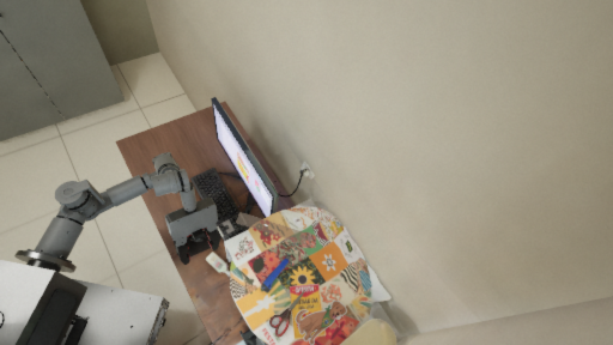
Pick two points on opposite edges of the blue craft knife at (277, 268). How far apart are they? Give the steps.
Real span ~ 13.6 cm
Edge pixels: (266, 286), (286, 256)
Span in the image = sqrt((286 - 266)**2 + (286 - 256)**2) = 36 px
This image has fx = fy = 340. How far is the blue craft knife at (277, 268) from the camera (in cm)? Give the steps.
Distance = focal length * real span / span in the image = 340 * 13.6 / 36 = 128.4 cm
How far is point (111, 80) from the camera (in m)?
2.591
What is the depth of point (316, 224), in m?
1.436
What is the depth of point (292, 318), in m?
1.251
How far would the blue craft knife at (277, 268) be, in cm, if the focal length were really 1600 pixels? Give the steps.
Distance = focal length * real span / span in the image = 1600 * 13.6 / 36 = 604.4 cm
